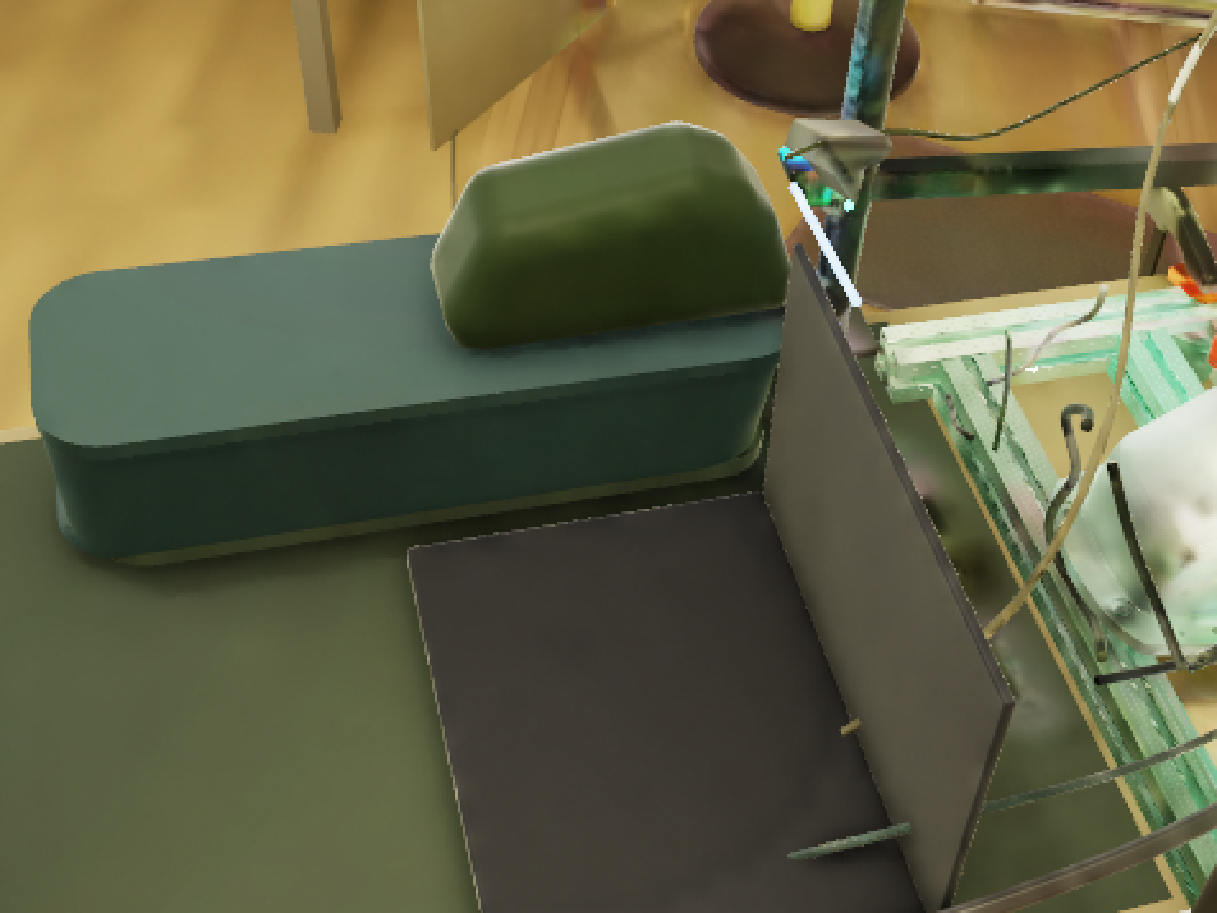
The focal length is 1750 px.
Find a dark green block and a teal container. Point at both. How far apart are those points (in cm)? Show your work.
Dark green block: at (625, 218), depth ≈ 97.0 cm
Teal container: at (295, 418), depth ≈ 96.1 cm
Gap in the image plane ≈ 21.2 cm
Depth gap = 97.0 − 96.1 = 0.9 cm
Straight-line distance = √(gap in the image plane² + depth gap²) = √(21.2² + 0.9²) = 21.2 cm
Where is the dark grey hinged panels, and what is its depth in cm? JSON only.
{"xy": [712, 638], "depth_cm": 102.6}
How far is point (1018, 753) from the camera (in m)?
1.014
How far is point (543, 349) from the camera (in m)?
1.018
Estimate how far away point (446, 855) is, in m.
0.930
